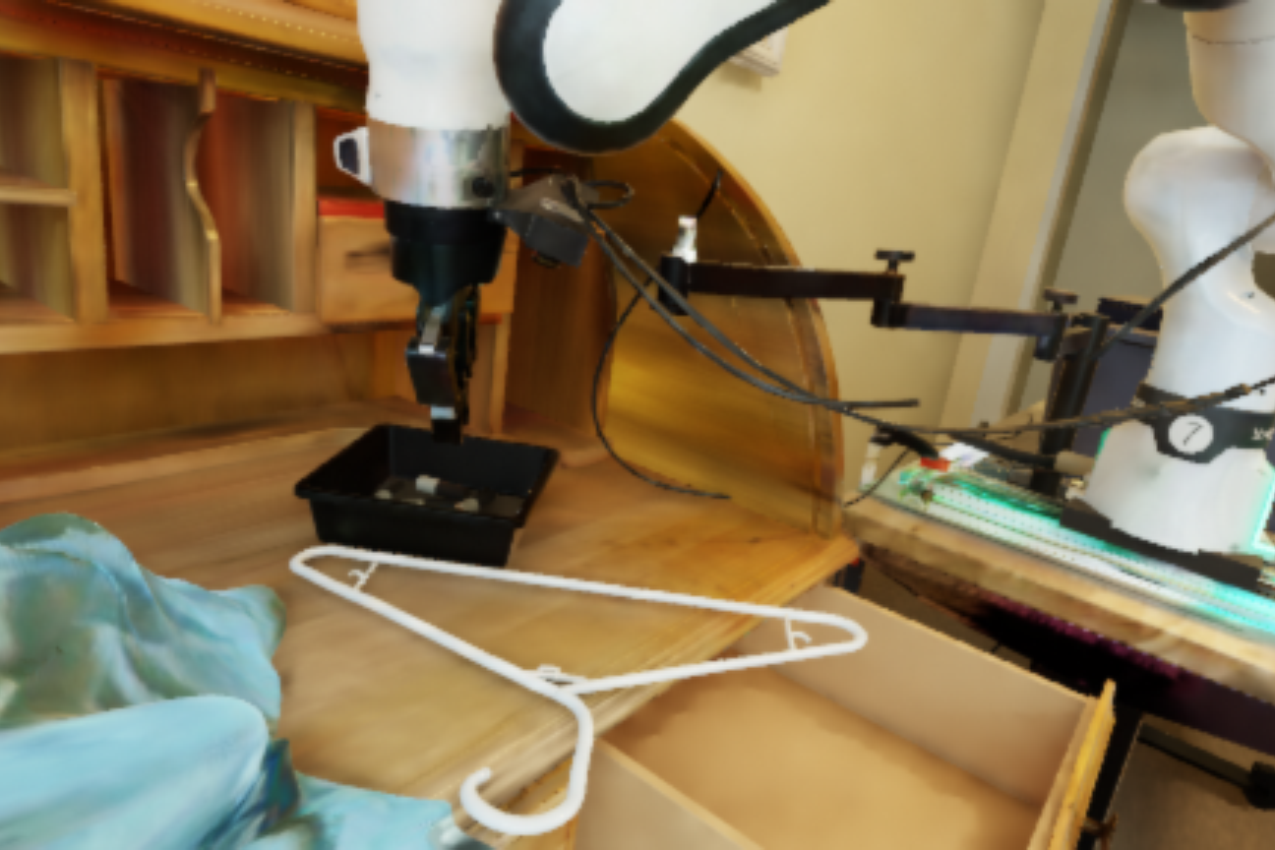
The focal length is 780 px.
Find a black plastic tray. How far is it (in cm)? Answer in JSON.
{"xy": [435, 532], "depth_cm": 59.1}
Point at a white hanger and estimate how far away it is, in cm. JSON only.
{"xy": [574, 792], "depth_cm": 39.0}
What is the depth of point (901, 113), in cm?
199.3
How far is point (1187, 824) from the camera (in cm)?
159.5
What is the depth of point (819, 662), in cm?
77.1
